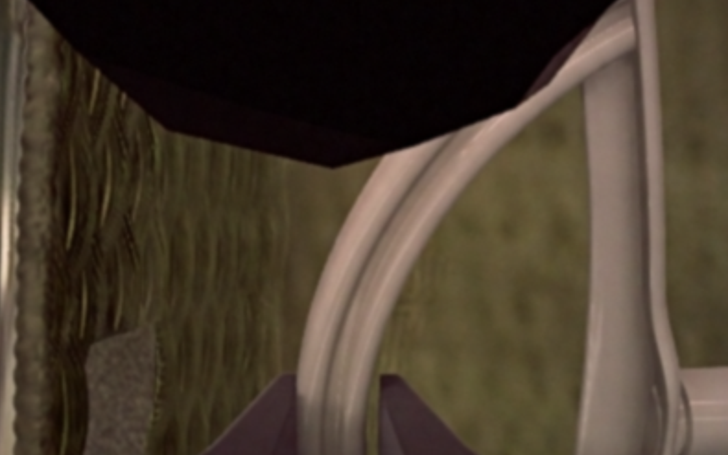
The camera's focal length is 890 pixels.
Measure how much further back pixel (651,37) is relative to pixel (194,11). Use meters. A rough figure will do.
0.08

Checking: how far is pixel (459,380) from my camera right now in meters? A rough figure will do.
0.28

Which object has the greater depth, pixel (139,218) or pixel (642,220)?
pixel (139,218)

